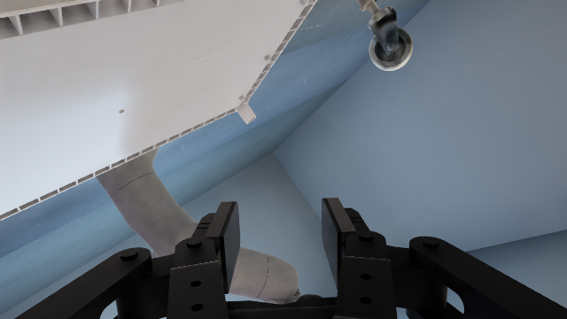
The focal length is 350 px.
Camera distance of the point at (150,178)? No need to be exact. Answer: ~0.79m.
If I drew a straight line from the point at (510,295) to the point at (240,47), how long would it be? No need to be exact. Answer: ~0.34m.
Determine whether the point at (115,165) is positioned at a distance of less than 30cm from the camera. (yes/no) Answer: No.
